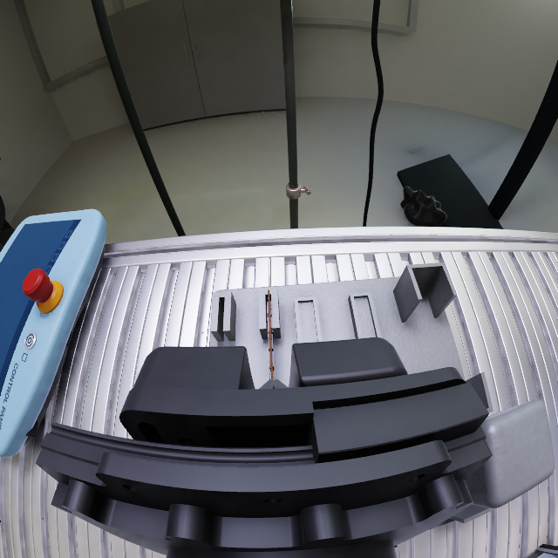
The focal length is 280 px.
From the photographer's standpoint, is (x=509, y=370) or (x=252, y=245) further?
(x=252, y=245)

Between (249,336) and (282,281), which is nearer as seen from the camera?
(249,336)

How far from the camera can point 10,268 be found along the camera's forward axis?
0.237m

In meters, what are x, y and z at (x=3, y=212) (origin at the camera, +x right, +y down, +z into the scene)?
(-1.265, -0.306, 0.801)

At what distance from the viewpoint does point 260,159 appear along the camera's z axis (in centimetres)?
180.8

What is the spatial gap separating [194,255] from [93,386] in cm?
16.8

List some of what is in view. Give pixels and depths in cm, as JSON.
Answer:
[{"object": "ram stick", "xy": [269, 325], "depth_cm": 19.3}]

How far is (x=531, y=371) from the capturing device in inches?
7.44

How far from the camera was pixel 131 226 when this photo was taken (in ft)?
5.004

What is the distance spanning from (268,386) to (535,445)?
0.370ft

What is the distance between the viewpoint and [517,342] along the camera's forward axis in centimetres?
20.1

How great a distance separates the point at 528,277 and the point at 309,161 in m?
1.721

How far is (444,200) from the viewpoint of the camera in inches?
57.86

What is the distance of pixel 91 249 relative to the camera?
242 millimetres

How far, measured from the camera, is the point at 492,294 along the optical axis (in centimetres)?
23.4

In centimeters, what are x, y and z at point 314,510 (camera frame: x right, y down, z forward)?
(0.5, 3.3, 2.9)

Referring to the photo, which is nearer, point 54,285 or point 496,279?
point 54,285

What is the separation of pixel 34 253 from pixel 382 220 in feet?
4.881
